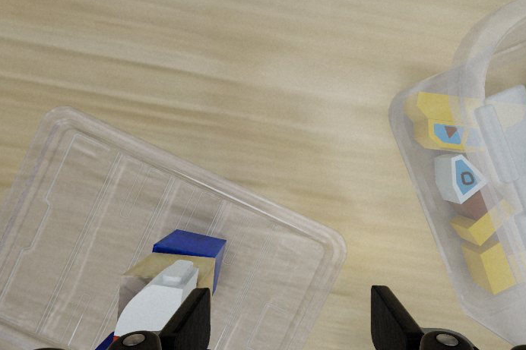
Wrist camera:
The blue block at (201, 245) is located 16 centimetres from the end effector's fingertips.
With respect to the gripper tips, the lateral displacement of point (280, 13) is 1 centimetre to the left.
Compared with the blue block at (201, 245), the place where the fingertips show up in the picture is lower.
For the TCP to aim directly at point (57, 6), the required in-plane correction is 22 centimetres to the left and 20 centimetres up.
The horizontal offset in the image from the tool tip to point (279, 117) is 1 centimetre to the left.
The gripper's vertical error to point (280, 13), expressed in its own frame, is 20 centimetres up.
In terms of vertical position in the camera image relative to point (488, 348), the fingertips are further up.
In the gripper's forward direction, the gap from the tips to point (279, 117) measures 17 centimetres.
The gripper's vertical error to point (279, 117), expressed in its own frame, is 10 centimetres up.
